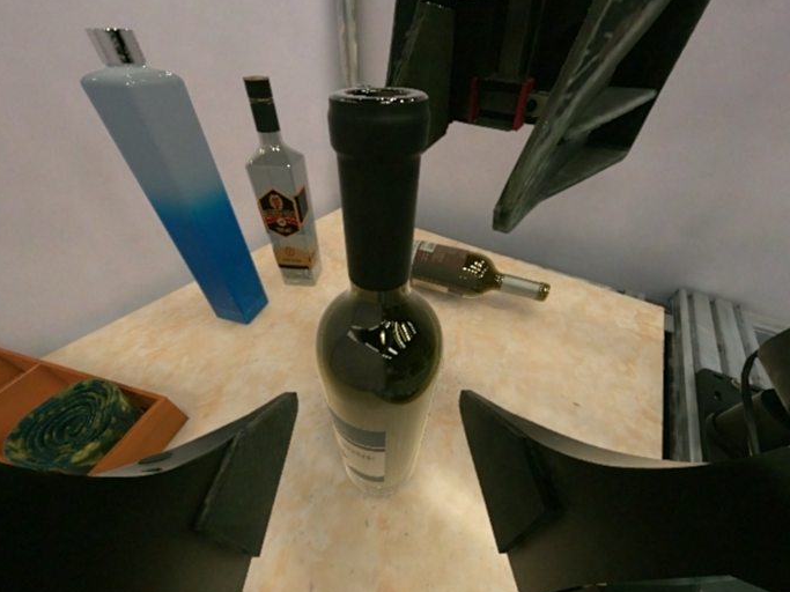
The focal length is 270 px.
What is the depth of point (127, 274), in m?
0.439
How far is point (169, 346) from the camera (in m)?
0.395
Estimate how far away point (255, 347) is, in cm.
39.4
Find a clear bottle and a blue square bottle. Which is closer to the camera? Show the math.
Clear bottle: pixel (287, 171), depth ≈ 35.4 cm
Blue square bottle: pixel (193, 204), depth ≈ 29.6 cm
Comparison: 29.6 < 35.4
Answer: blue square bottle
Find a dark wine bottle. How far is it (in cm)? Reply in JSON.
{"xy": [385, 394], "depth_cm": 13.1}
